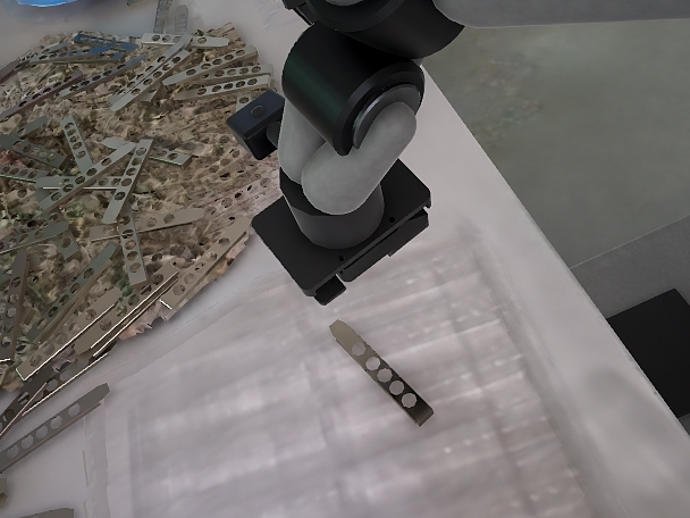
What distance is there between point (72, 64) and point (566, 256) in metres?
1.062

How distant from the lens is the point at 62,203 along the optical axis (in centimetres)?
73.6

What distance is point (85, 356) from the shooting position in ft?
2.043

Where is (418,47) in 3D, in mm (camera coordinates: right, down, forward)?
(33, -96, 298)

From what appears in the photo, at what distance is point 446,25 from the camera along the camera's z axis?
0.953ft

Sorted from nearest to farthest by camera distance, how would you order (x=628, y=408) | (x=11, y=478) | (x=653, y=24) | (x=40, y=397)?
(x=628, y=408) → (x=11, y=478) → (x=40, y=397) → (x=653, y=24)

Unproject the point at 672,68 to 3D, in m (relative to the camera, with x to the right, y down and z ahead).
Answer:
(0.839, -0.487, 1.678)

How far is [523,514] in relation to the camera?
0.462 m

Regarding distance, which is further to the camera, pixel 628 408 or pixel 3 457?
pixel 3 457

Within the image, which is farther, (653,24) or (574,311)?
(653,24)

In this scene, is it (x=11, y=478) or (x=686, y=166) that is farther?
(x=686, y=166)

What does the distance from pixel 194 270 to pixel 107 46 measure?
1.391 feet

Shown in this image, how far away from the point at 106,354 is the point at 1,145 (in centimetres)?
33.7

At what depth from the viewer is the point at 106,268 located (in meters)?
0.680

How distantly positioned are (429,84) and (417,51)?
0.444m

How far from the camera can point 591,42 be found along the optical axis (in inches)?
70.80

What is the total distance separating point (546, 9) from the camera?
24.3 cm

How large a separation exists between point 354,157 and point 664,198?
135.5 centimetres

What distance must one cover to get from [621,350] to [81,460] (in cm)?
46.4

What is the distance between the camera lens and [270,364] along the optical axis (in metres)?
0.580

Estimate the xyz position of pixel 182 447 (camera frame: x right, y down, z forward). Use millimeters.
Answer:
(-137, 158, 557)

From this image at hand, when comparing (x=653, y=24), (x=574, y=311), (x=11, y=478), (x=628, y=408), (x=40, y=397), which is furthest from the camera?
(x=653, y=24)

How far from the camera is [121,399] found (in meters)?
0.596
